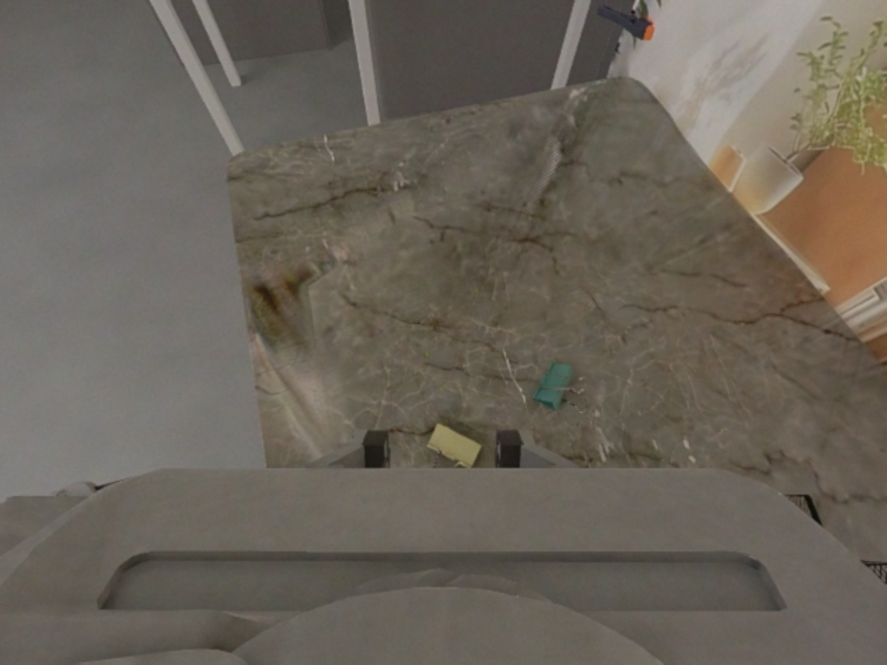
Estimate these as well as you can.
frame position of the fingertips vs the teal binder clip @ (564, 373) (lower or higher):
lower
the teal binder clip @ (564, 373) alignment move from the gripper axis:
right 13.3 centimetres, down 4.9 centimetres
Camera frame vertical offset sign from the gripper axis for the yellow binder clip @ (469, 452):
down
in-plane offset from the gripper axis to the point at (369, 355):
left 8.5 centimetres, down 3.7 centimetres
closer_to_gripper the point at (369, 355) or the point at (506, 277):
the point at (369, 355)
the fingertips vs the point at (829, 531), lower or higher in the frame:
higher
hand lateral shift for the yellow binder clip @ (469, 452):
right 2.6 centimetres
